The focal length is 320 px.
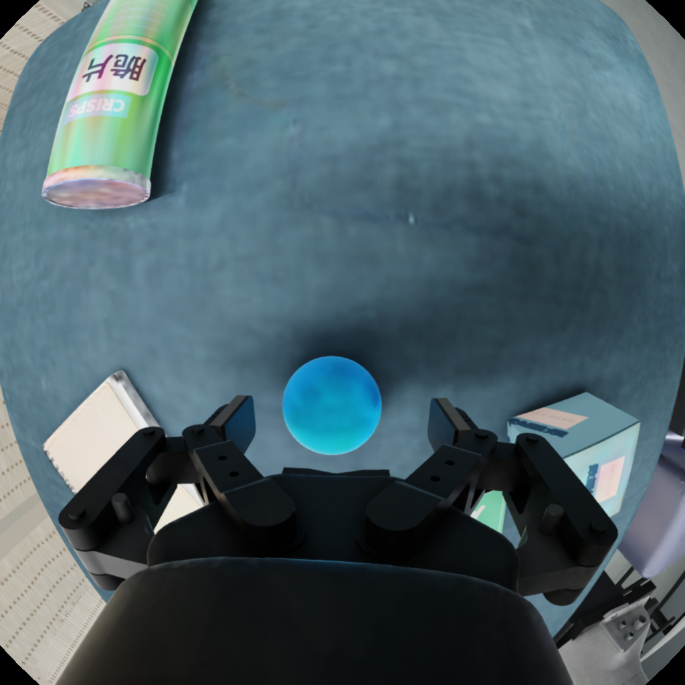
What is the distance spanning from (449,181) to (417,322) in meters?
0.086

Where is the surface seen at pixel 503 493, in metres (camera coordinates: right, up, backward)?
(0.060, -0.057, -0.098)

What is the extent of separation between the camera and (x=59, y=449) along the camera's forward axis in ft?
0.623

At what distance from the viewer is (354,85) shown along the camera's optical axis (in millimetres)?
148

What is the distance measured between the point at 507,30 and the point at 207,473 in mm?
321

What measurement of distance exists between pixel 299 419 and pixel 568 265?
191 millimetres

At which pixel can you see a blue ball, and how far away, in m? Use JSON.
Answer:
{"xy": [320, 412], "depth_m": 0.134}

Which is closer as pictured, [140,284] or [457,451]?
[457,451]

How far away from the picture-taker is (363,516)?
66 millimetres

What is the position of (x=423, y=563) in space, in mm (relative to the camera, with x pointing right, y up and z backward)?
(16, -44, -50)

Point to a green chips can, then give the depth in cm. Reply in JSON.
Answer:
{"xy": [107, 98], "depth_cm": 9.4}

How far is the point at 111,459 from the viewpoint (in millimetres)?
76

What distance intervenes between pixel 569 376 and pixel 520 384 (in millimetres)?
44

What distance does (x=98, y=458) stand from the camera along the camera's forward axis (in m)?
0.189

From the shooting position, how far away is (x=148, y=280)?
0.567 feet

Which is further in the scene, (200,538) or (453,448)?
(453,448)

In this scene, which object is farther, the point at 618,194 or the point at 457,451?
the point at 618,194

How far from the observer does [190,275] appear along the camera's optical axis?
0.565ft

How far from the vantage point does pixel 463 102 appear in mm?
148
